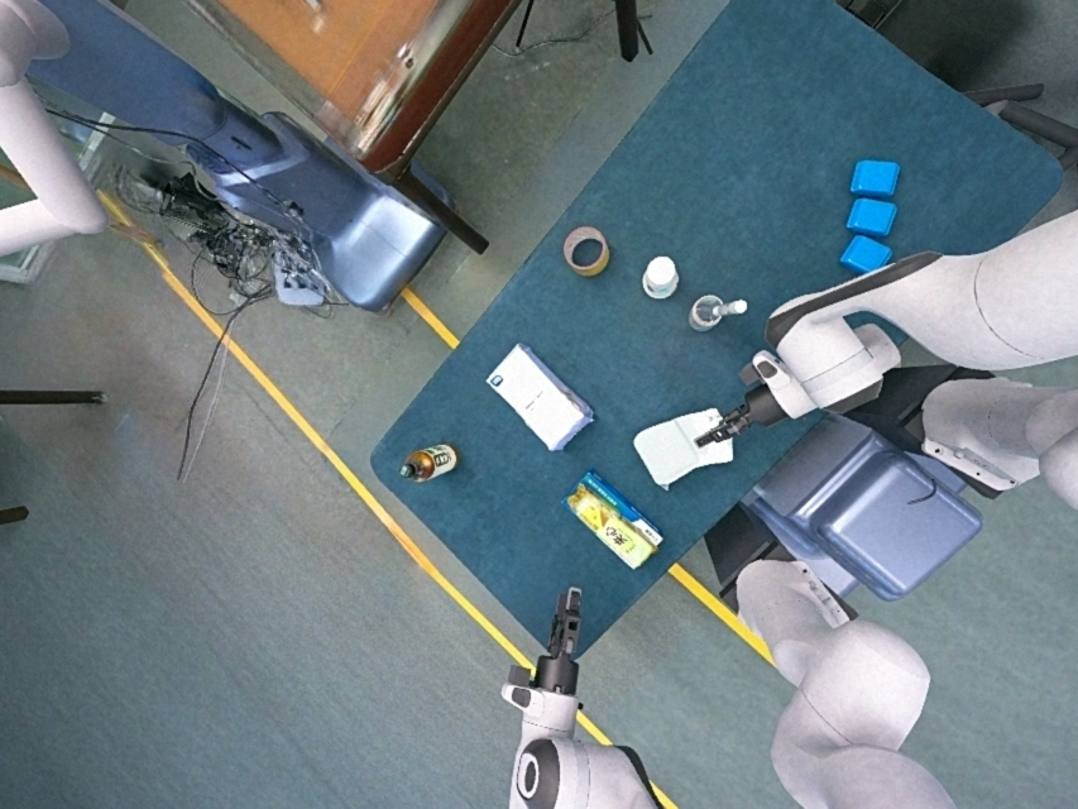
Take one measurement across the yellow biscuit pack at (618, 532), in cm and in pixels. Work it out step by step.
Physical span ≈ 19.7 cm
Edge pixels: (575, 493), (647, 558)
Apparent span = √((647 − 575)² + (558 − 493)²) = 97 px
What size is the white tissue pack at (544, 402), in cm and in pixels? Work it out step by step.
Physical span ≈ 22.2 cm
Edge pixels: (503, 361), (576, 434)
Apparent span = √((576 − 503)² + (434 − 361)²) = 103 px
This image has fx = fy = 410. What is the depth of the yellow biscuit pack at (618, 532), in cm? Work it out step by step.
Depth = focal length × physical span / apparent span = 410 × 19.7 / 97 = 83.3 cm
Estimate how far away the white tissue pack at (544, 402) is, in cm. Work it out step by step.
Depth = focal length × physical span / apparent span = 410 × 22.2 / 103 = 88.4 cm
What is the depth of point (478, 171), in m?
1.749
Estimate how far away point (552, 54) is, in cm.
166.2
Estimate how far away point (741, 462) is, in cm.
88.7
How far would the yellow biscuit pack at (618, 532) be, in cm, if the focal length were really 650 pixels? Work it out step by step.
Depth = focal length × physical span / apparent span = 650 × 19.7 / 97 = 132.0 cm
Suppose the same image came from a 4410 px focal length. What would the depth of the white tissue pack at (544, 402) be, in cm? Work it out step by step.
Depth = focal length × physical span / apparent span = 4410 × 22.2 / 103 = 950.5 cm
